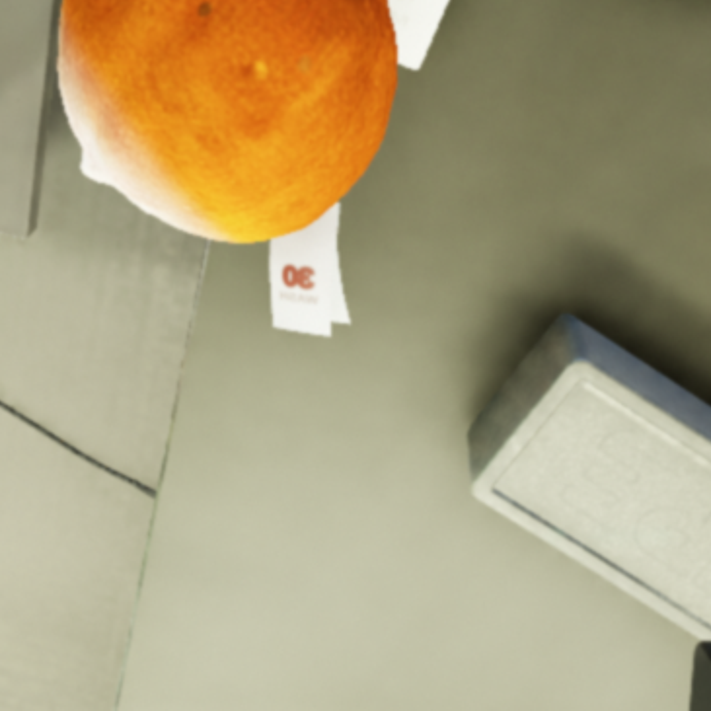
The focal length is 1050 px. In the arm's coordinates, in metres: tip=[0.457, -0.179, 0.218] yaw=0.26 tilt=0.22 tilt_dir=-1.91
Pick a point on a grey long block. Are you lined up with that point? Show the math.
Grey long block: at (614, 480)
Spot straight below the gripper: (380, 212)
Offset right in the picture ≈ 0.064 m
Offset up in the picture ≈ -0.060 m
Picture right, in the arm's axes = (cos(yaw), sin(yaw)) = (cos(0.26), sin(0.26)) = (0.966, 0.257)
Picture up, in the arm's axes = (-sin(yaw), cos(yaw)) = (-0.257, 0.966)
Move = offset right * picture right + offset up * picture up = 0.064 * (0.966, 0.257) + (-0.060) * (-0.257, 0.966) = (0.077, -0.042) m
New position = tip + move = (0.457, -0.179) + (0.077, -0.042) = (0.534, -0.221) m
Length of the move = sqrt(0.077^2 + (-0.042)^2) = 0.088 m
Lined up (within 0.02 m)? 0.088 >= 0.02, so no
